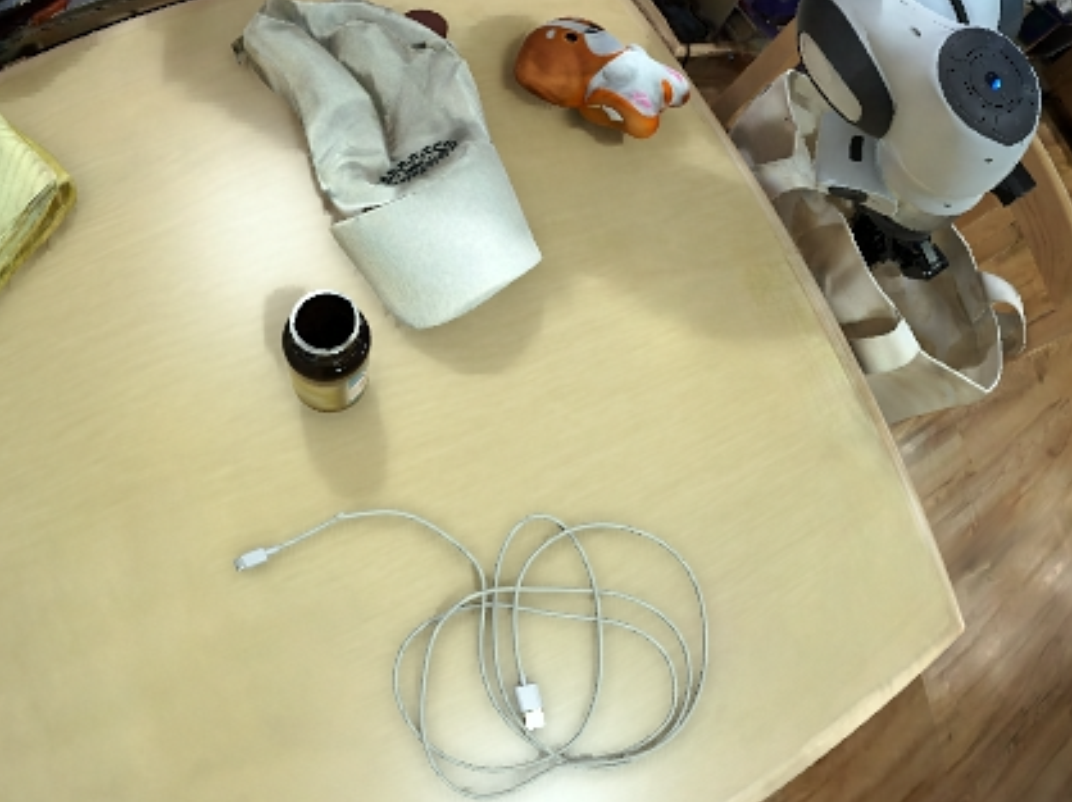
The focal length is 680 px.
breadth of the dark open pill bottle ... 4.5 cm
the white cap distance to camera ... 43.0 cm
